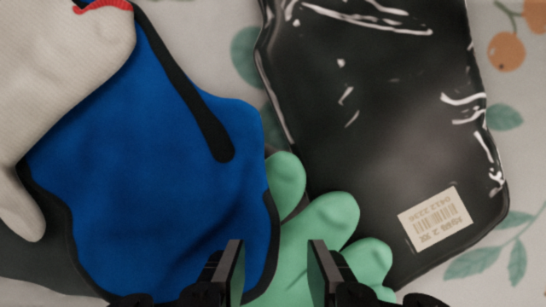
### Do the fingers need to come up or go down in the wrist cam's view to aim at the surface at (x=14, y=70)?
up

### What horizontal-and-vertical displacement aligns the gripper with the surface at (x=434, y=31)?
right by 82 millimetres, up by 111 millimetres

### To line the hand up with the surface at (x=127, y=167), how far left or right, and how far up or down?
left by 79 millimetres, up by 41 millimetres

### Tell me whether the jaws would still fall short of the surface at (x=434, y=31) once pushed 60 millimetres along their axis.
no

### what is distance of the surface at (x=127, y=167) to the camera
139 millimetres

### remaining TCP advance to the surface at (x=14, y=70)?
24 millimetres

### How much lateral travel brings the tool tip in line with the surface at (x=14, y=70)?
left by 134 millimetres

